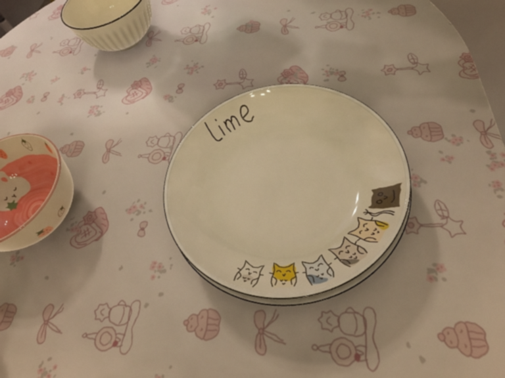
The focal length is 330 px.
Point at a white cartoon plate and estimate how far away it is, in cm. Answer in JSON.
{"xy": [246, 201], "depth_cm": 30.1}
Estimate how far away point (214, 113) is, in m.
0.33
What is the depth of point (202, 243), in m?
0.27
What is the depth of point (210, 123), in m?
0.33
